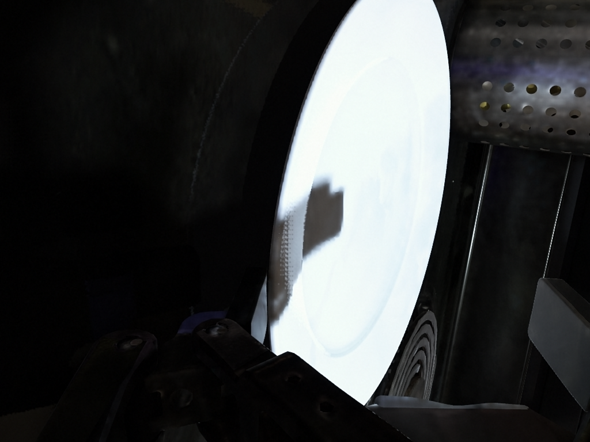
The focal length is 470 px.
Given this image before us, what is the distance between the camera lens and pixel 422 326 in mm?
409

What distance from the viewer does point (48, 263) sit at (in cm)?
10.2

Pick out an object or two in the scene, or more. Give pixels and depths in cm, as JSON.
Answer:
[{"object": "white plate", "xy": [336, 286], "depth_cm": 22.9}]

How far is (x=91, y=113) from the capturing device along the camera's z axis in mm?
105

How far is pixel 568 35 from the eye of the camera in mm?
316

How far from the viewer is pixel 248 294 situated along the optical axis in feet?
0.423

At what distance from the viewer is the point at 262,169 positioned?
16.8 centimetres

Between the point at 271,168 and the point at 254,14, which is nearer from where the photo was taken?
the point at 254,14

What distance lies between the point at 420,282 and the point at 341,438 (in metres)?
0.275

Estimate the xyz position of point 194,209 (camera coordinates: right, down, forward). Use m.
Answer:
(-0.030, -0.004, 0.140)

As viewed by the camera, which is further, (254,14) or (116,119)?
(254,14)

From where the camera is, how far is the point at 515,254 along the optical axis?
0.538 meters

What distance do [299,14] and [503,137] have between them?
0.257 meters

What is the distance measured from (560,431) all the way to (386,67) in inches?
7.37

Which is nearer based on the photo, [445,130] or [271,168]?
[271,168]

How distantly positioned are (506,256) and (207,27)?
502mm

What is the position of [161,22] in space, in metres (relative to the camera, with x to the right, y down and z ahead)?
(-0.033, -0.050, 0.117)

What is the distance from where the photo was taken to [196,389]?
4.14 inches
